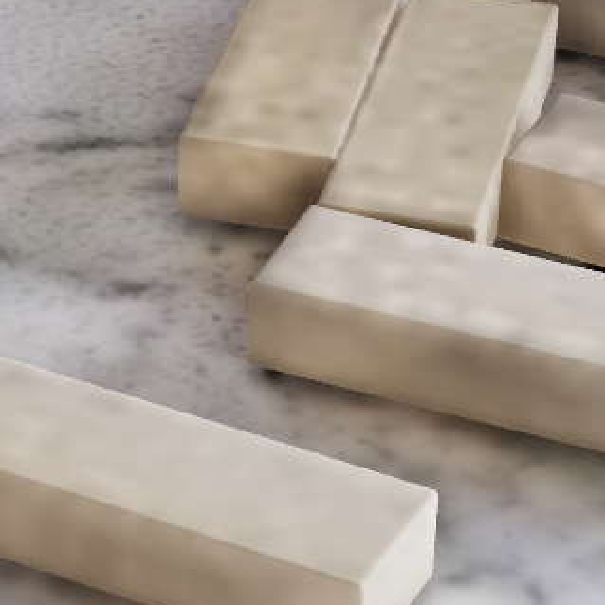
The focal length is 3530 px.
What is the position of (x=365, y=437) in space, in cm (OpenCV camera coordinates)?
(0.9, 1.9, 51.2)

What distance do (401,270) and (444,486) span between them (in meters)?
0.037

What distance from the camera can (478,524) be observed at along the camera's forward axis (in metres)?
0.495

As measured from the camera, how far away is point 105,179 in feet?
1.869

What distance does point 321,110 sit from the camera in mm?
560

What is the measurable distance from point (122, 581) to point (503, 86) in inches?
5.19

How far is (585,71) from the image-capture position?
606mm

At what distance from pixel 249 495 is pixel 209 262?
0.084 metres

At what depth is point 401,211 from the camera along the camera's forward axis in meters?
0.535

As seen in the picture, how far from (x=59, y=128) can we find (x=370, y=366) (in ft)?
0.300

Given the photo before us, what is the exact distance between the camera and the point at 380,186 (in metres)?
0.541

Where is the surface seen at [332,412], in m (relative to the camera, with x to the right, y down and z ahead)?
(0.004, 0.016, 0.517)

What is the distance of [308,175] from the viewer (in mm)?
551

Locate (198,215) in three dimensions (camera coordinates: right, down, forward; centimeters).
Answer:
(-1.7, -1.4, 55.9)

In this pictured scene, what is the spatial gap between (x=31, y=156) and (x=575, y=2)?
10.0cm

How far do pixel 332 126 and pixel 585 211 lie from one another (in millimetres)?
42

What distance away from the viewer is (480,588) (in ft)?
1.583

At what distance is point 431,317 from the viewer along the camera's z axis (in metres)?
0.511
